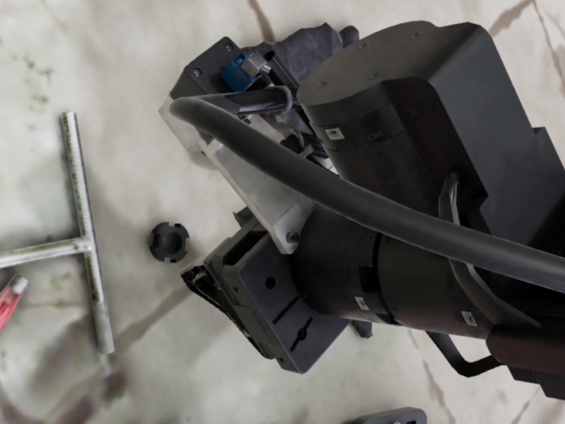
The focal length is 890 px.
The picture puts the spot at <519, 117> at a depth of 31 cm.
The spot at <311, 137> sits 40 cm from the camera.
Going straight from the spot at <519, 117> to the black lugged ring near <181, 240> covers 28 cm.
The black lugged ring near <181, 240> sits 54 cm from the camera.
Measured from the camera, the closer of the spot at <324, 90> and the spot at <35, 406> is the spot at <324, 90>.
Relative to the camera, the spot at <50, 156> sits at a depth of 50 cm.
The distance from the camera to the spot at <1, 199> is 48 cm.
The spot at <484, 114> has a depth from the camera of 30 cm.
